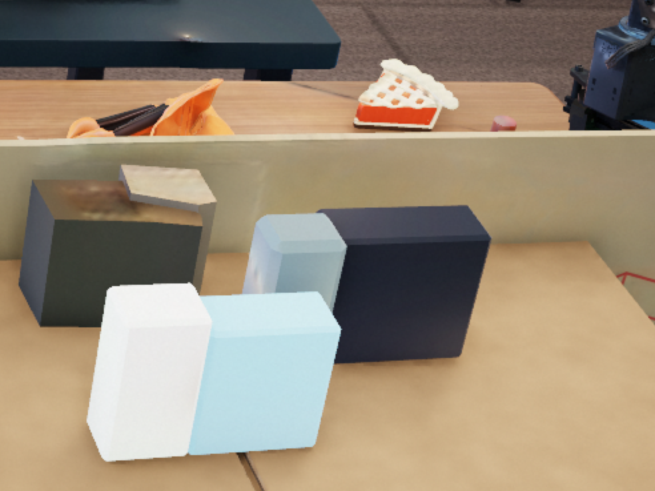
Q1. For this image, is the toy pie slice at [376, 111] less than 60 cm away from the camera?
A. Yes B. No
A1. B.

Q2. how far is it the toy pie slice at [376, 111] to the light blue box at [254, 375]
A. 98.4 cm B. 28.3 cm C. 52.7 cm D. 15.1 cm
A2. C.

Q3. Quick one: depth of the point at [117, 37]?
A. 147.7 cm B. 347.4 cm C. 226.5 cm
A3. A.

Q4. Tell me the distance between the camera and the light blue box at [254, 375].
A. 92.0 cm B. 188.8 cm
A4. A.

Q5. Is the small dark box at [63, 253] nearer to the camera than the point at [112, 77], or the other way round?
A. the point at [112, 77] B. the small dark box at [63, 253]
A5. B.

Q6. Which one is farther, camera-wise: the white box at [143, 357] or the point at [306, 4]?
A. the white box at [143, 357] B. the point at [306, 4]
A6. B.

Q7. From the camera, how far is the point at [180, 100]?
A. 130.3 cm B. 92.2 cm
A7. A.

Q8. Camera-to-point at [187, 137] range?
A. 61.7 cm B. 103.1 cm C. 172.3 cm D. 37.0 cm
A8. B.

